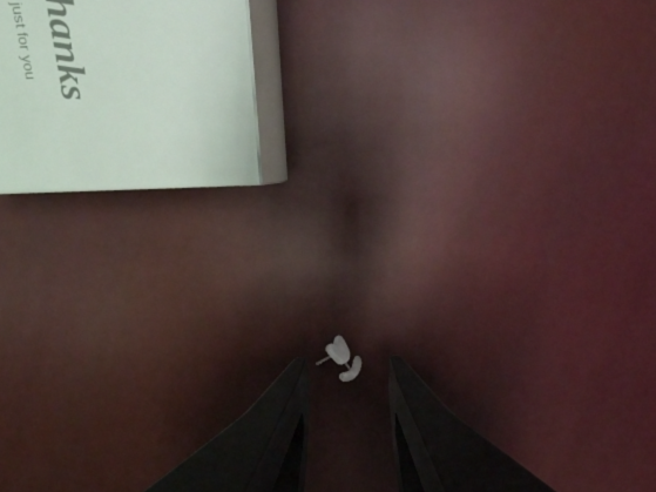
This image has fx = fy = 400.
the earring at pixel (336, 352) sideways correction: left 0.4 cm
end effector move to the spot at (36, 464) (L/R, U/D, F/B): left 10.9 cm / down 4.9 cm / forward 0.7 cm
hand-frame displacement to the spot at (489, 263): right 4.3 cm / up 2.3 cm / forward 2.3 cm
forward reach from the gripper tips to the earring at pixel (336, 352): 0.9 cm
